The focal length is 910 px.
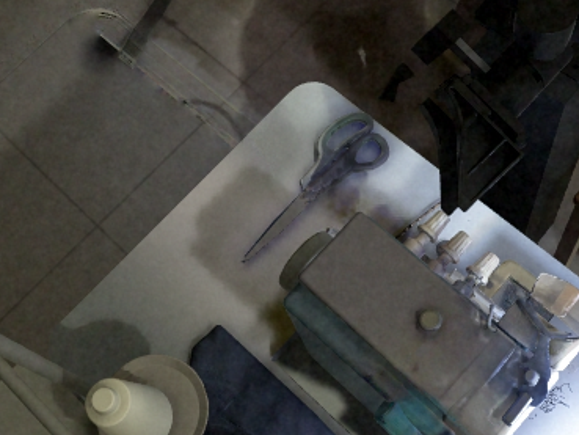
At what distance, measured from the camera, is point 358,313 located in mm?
865

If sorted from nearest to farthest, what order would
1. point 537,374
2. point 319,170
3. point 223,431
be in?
point 537,374 < point 223,431 < point 319,170

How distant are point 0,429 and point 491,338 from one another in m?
0.60

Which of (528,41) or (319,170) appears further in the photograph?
(319,170)

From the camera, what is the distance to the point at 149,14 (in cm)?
216.2

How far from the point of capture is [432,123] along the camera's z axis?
37.62 inches

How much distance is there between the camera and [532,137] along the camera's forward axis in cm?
127.9

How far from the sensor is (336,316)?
0.88 metres

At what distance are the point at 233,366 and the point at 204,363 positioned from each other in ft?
0.11

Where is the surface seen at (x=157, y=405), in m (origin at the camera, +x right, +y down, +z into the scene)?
(-0.129, 0.184, 0.902)

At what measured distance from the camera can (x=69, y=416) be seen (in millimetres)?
1089

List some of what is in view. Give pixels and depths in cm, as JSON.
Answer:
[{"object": "scissors", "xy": [342, 167], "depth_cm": 113.8}]

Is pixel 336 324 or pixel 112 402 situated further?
pixel 336 324

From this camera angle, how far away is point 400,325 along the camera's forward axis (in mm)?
855

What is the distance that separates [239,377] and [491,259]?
0.34m

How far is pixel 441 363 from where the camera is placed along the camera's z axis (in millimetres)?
839

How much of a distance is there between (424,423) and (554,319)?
0.20 metres

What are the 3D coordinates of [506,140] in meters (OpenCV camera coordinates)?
(0.209, -0.074, 0.883)
